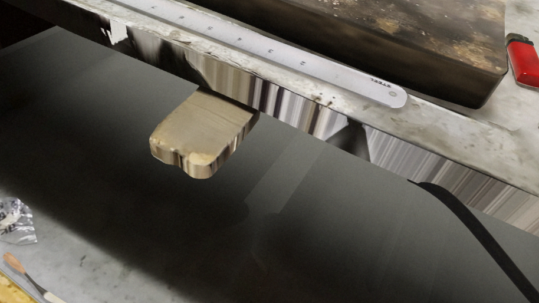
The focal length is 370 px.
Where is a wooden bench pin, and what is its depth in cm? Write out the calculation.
Location: (202, 116)
Edge pixels: (175, 108), (232, 153)
Apparent span = √((232 - 175)² + (153 - 108)²) = 73 px
True span ≈ 5.0 cm
Depth = focal length · true span / apparent span = 370 · 5.0 / 73 = 25.3 cm
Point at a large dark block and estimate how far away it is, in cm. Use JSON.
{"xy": [339, 16], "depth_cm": 26.0}
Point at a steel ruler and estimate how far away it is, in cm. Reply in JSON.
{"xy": [353, 83], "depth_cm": 24.9}
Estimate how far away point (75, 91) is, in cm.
53.3
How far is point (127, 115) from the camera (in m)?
0.51
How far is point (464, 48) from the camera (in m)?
0.25
